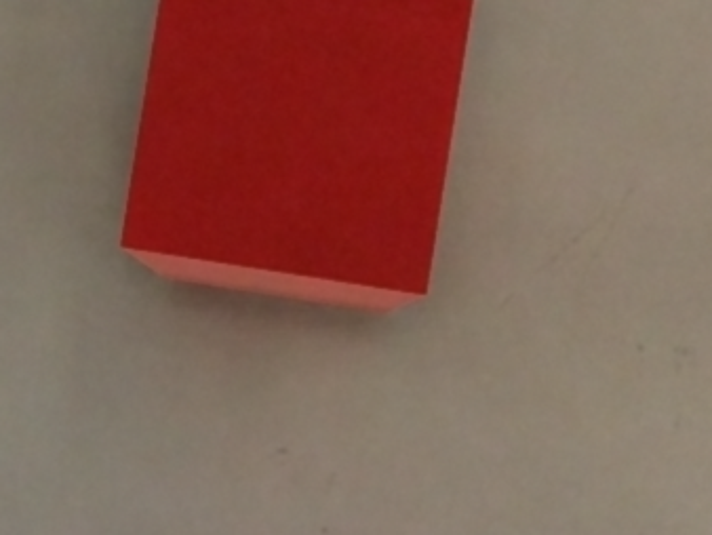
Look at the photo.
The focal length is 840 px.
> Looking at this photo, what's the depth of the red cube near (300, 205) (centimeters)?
Close to 13.6 centimeters.
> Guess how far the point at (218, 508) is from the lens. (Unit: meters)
Its depth is about 0.178 meters.
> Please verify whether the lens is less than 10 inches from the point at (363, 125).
Yes.
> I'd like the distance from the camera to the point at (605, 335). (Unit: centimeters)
Roughly 19.0 centimeters from the viewpoint.
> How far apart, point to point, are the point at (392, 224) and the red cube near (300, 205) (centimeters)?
~1.5 centimeters
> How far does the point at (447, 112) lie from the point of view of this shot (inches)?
The camera is 5.5 inches from the point at (447, 112).
